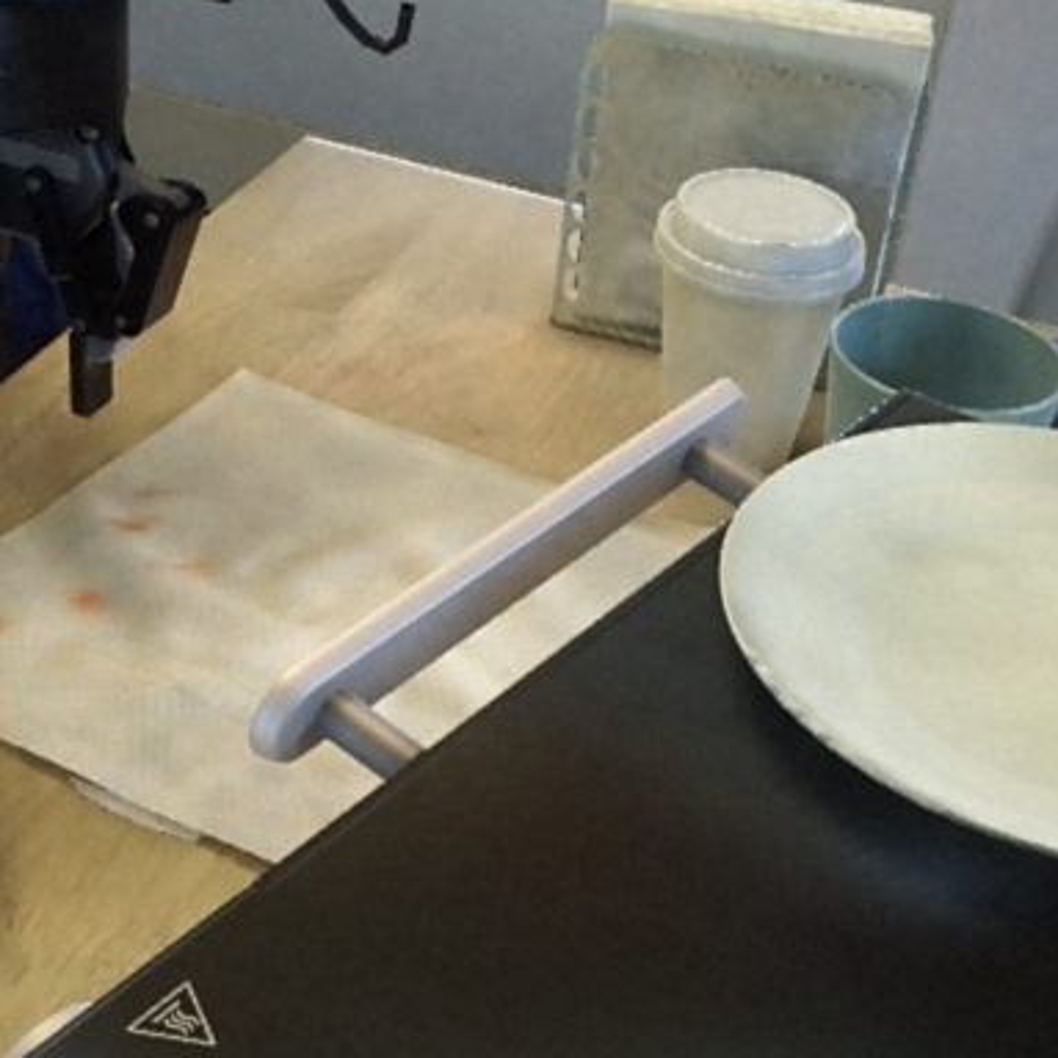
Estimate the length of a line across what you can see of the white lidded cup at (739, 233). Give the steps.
True size: about 8.9 cm
Edge pixels: (657, 224), (864, 249)
Size in the image = sqrt((864 - 657)^2 + (249 - 224)^2) = 209 px
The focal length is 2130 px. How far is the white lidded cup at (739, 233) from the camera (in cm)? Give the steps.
Distance from the camera = focal length * true size / size in the image = 2130 * 8.9 / 209 = 90.7 cm
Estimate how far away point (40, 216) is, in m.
0.793
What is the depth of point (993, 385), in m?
0.841
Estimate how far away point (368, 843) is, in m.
0.441
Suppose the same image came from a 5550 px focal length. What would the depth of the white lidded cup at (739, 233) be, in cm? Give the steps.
Distance from the camera = focal length * true size / size in the image = 5550 * 8.9 / 209 = 236.3 cm
